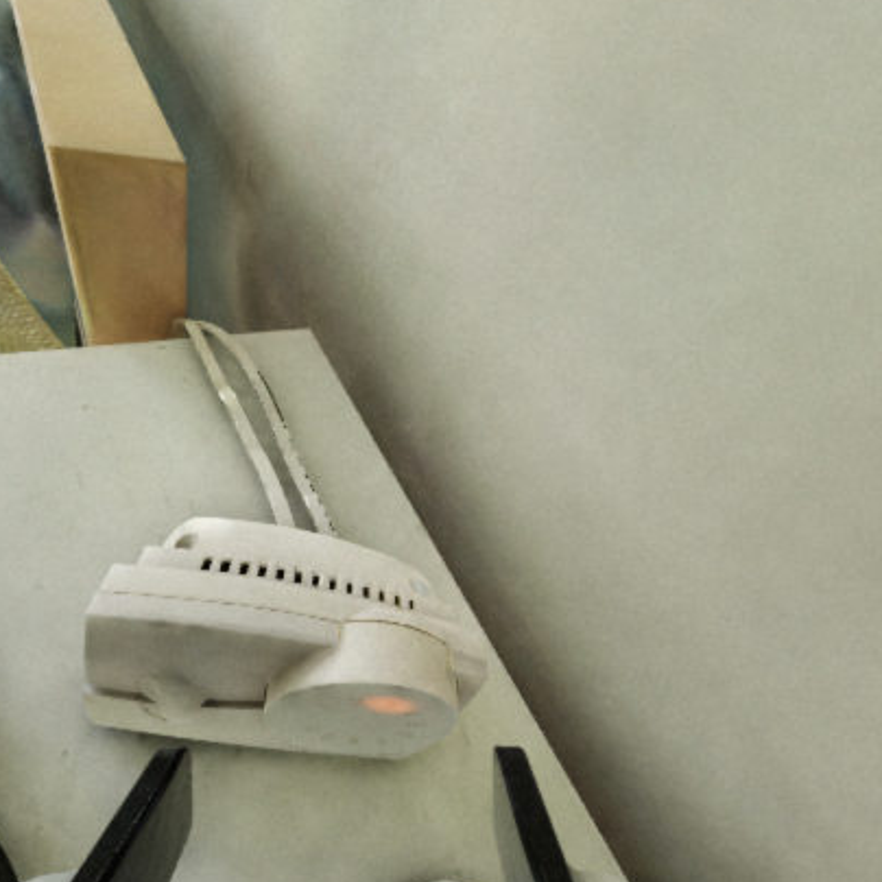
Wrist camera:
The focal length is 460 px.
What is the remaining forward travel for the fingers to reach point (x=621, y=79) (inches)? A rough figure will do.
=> 2
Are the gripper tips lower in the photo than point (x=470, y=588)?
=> yes
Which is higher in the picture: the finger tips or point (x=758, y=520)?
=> point (x=758, y=520)
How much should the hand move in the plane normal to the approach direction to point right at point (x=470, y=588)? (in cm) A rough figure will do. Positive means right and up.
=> 6, -3
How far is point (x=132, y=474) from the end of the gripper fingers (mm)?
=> 145
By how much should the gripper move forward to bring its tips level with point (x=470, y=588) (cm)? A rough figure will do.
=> 17
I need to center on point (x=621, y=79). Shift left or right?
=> right
